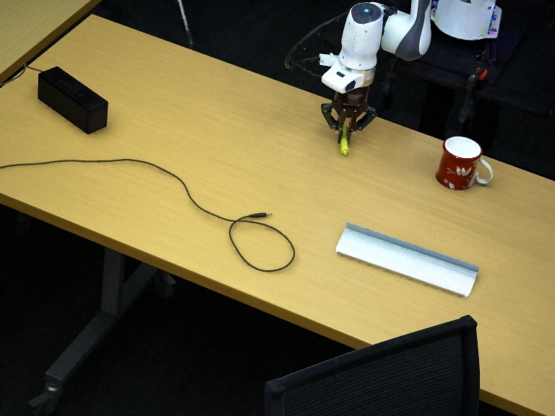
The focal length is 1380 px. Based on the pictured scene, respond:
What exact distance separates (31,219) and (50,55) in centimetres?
78.4

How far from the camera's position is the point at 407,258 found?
2977 millimetres

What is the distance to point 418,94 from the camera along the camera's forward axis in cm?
490.0

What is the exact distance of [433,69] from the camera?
3465mm

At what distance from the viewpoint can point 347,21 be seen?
10.153 ft

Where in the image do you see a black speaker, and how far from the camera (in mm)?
(62, 87), 3207 mm

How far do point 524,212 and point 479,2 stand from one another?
594 millimetres

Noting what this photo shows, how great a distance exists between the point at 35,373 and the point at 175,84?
84.6 centimetres

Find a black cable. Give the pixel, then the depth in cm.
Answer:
(260, 214), 303.5 cm

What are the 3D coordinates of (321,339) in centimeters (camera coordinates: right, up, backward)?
(12.3, -36.4, -383.9)

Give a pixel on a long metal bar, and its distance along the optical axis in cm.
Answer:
(397, 256), 297.8 cm

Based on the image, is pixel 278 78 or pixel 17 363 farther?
pixel 278 78

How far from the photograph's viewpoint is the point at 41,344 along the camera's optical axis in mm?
3682

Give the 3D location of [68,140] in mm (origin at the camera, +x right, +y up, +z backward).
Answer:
(-480, 155, -3174)

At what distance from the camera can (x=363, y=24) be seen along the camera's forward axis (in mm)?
3067

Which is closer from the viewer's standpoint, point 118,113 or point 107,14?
point 118,113

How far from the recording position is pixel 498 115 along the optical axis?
4463 mm

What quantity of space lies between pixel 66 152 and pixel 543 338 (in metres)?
1.136

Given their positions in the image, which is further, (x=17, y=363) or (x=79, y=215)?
(x=17, y=363)

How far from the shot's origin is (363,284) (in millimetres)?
2911
